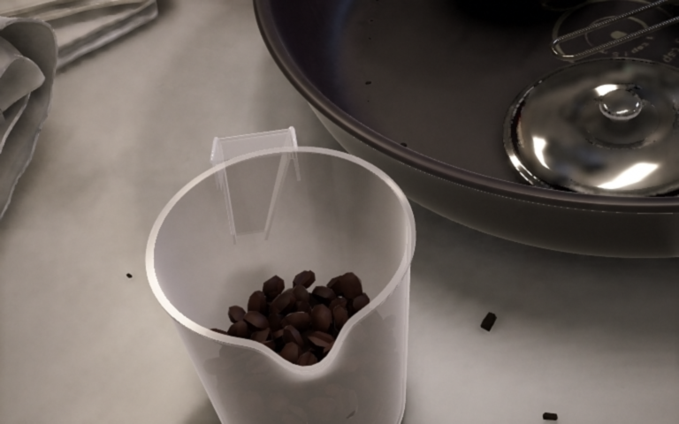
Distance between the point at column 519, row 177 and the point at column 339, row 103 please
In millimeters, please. Somewhere around 87 mm.
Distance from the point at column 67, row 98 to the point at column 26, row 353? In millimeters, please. approx 147 mm
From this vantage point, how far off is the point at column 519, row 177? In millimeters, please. It's 488 mm away.
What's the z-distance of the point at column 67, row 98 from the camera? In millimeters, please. Close to 562 mm.
